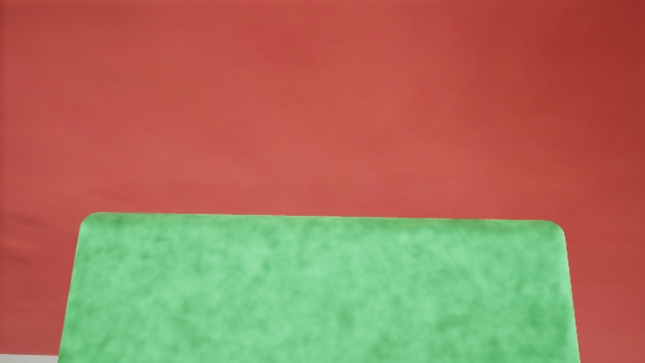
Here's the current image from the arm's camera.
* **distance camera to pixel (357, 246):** 0.076 meters.
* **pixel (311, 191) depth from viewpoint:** 0.205 meters.
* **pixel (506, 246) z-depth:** 0.075 meters.
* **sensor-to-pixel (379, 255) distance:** 0.075 meters.
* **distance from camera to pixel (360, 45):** 0.151 meters.
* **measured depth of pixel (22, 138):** 0.185 meters.
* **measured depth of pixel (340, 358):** 0.071 meters.
